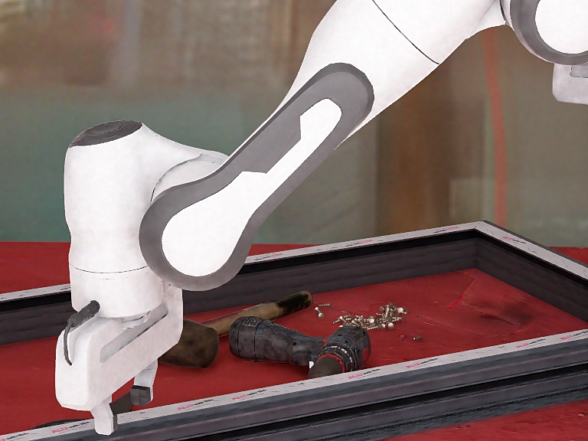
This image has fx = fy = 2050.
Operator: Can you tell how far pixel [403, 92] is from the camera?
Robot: 1.89 m
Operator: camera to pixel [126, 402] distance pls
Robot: 2.42 m
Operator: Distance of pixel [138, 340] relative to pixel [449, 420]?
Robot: 0.49 m
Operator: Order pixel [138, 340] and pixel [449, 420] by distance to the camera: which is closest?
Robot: Pixel [138, 340]
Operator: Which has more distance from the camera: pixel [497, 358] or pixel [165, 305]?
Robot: Pixel [497, 358]
